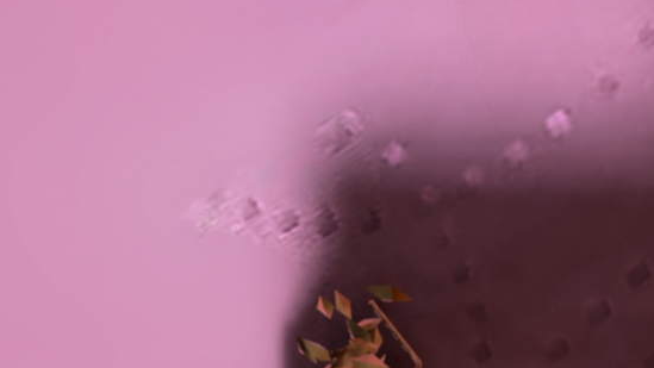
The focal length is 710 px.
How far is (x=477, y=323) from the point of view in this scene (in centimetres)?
12.5

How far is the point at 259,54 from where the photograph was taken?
11.1 cm

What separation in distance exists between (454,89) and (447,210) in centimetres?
2.0

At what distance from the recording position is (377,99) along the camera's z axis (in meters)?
0.112

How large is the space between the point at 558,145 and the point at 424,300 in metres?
0.035

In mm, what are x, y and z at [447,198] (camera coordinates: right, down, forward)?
(20, 2, 117)

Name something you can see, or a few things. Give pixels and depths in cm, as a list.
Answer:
- rose gold earring (353, 362): 12.0 cm

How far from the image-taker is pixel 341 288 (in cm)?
12.5

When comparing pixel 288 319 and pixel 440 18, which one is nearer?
pixel 440 18

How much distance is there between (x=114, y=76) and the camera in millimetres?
114

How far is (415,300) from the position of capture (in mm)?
124

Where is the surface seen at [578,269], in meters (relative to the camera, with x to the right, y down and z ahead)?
(0.043, 0.015, 0.120)

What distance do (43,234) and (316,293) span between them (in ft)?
0.160

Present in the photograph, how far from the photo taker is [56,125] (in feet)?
0.385

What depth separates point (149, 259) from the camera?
0.410 ft
